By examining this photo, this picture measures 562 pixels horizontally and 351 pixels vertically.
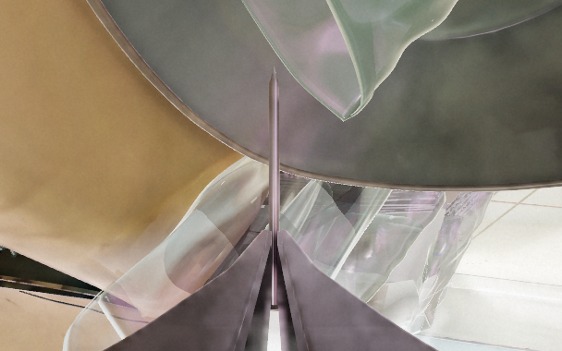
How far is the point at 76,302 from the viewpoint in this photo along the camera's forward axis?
0.973 feet

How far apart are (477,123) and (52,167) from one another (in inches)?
8.17

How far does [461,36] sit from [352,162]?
9.6cm

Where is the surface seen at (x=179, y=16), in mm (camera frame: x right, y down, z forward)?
(-41, -65, 139)

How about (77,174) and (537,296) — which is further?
(537,296)

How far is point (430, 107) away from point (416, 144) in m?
0.02

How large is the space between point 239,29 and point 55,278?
258 mm

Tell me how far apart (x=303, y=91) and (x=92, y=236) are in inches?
5.05

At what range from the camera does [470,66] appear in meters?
0.20

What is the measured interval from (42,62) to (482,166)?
205 mm

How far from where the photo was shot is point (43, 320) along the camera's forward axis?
12.80 inches

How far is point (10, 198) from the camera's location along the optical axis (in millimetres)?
121

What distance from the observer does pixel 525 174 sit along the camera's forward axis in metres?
0.18

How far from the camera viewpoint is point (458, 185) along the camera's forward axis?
186 millimetres

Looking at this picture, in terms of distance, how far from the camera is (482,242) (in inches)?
25.14

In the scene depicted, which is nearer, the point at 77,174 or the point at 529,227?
the point at 77,174

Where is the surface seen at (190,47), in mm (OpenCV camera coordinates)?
(-39, -56, 148)

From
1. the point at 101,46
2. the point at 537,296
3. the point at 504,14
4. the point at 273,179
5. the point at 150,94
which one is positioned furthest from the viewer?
the point at 537,296

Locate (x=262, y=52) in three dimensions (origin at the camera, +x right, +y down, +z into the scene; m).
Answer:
(-0.009, -0.063, 0.174)

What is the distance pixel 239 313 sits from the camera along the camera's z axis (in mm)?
44

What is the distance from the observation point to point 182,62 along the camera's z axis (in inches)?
5.83

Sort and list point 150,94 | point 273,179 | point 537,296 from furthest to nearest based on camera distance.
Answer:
1. point 537,296
2. point 150,94
3. point 273,179
